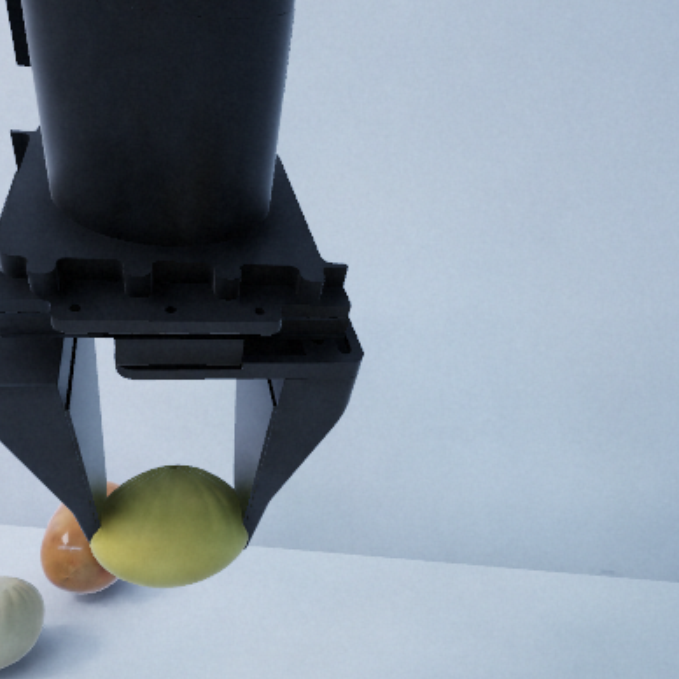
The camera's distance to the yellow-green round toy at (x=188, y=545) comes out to 15.5 cm.
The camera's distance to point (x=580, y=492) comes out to 38.6 cm.
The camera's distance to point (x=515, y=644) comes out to 29.6 cm.
